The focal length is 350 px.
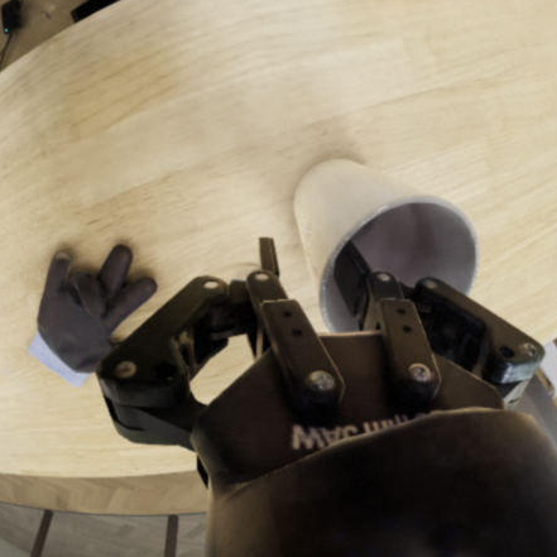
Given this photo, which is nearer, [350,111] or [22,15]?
[350,111]

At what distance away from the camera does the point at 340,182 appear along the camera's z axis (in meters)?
0.184

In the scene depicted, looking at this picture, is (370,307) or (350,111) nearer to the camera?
(370,307)

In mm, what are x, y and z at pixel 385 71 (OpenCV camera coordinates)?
(83, -150, 218)

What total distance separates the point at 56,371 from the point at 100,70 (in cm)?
30.4

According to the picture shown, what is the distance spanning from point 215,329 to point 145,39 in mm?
205

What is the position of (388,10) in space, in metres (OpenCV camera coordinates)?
(0.086, -0.192, 0.194)

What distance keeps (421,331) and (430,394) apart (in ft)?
0.075

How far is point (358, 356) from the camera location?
9.5 cm

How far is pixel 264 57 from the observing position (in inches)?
8.10

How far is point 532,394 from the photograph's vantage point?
1.891 feet

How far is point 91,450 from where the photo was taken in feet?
1.330

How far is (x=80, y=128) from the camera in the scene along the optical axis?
21.2 cm

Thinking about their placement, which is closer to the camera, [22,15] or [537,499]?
[537,499]

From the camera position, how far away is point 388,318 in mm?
100

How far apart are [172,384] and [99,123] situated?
22.0 centimetres

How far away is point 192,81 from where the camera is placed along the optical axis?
0.683 ft

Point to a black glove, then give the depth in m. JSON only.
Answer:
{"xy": [89, 305], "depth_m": 0.256}
